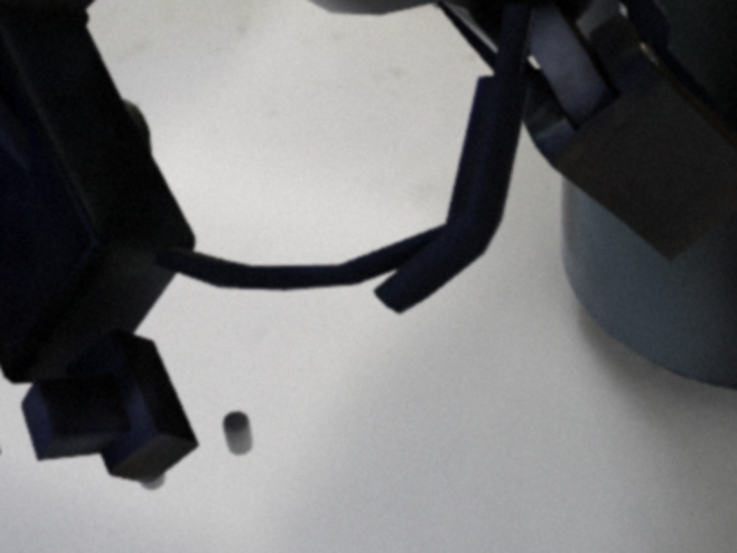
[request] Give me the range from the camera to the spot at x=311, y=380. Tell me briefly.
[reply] Depth: 516 millimetres.
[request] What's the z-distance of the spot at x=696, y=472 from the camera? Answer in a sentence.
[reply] Its depth is about 480 millimetres.
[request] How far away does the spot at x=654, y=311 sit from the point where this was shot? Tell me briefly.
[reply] Roughly 480 millimetres from the viewpoint.
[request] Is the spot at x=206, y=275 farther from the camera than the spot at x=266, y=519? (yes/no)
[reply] No
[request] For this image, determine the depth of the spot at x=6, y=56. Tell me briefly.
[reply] Roughly 315 millimetres.
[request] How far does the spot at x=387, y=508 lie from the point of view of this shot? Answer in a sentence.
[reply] The camera is 482 millimetres from the spot at x=387, y=508.
